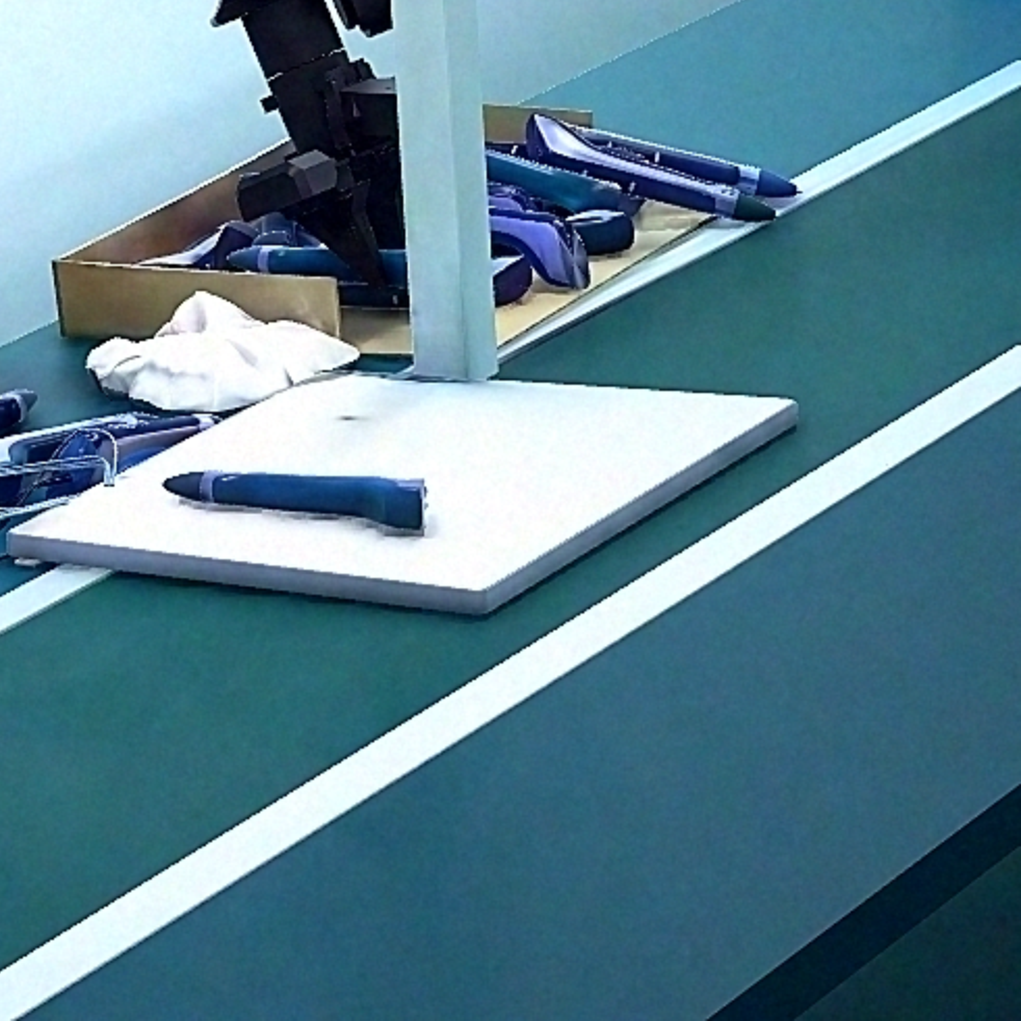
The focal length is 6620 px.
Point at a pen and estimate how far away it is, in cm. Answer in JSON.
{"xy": [639, 175], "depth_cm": 463.5}
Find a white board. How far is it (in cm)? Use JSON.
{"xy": [522, 477], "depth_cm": 399.2}
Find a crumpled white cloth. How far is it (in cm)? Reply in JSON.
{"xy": [219, 362], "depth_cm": 425.7}
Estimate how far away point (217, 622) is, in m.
3.80
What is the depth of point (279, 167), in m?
4.34
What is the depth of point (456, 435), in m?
4.09
